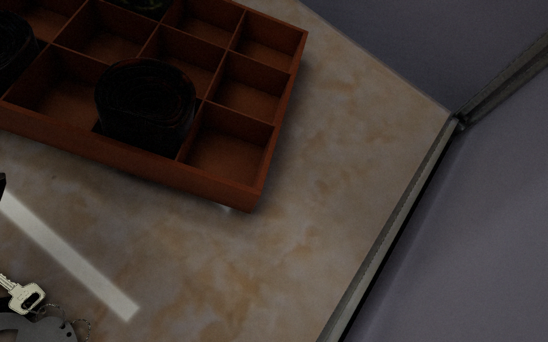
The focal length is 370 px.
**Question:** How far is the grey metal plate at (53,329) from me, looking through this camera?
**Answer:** 30.6 centimeters, roughly.

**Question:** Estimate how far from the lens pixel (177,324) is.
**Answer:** Looks like 33.8 centimeters.

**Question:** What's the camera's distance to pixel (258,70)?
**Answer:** It's about 46.6 centimeters away.

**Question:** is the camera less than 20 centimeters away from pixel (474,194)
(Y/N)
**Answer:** N.

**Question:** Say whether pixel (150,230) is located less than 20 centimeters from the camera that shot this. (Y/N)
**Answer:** N.

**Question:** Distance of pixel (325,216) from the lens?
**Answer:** About 43.3 centimeters.

